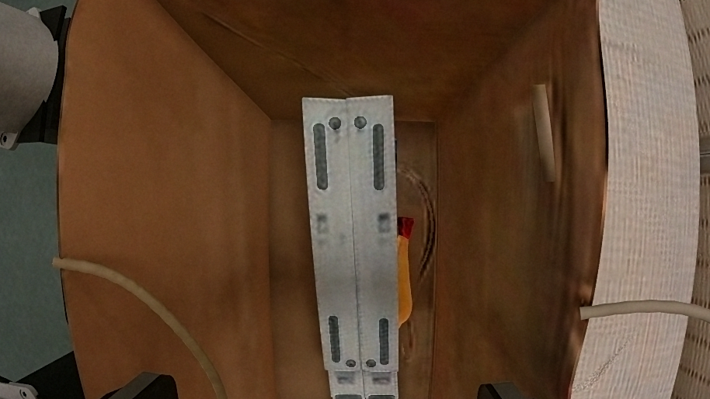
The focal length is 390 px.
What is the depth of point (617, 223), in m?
0.34
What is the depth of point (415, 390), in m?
0.35
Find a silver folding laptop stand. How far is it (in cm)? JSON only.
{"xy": [369, 305], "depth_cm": 28.9}
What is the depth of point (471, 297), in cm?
21.3
